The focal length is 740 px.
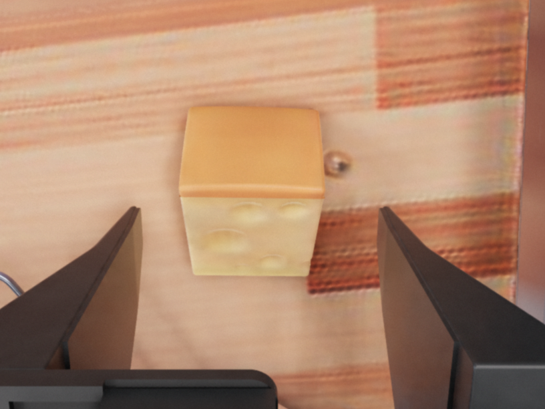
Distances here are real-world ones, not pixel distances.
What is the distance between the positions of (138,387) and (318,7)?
120 mm

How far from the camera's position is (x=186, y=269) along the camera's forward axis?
0.242 meters

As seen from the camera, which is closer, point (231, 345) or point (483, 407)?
point (483, 407)

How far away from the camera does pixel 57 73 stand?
0.212m

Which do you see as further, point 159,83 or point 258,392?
point 159,83

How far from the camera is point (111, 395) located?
124 millimetres

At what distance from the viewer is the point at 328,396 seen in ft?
0.872

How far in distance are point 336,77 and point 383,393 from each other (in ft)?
0.386

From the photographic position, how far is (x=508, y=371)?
0.433ft

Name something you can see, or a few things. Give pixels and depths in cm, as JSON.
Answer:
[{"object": "yellow cheese wedge", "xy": [276, 169], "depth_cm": 19.4}]

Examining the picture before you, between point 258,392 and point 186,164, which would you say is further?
point 186,164

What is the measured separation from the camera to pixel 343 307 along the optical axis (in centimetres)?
24.9

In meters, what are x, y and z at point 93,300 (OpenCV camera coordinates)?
(-0.037, 0.020, 0.155)

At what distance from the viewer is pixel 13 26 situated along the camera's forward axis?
205 millimetres

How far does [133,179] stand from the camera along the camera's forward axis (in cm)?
22.7

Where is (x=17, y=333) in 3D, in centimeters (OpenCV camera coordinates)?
(-4.8, 2.4, 13.9)

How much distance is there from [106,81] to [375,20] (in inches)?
3.08

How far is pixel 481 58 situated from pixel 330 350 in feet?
0.360
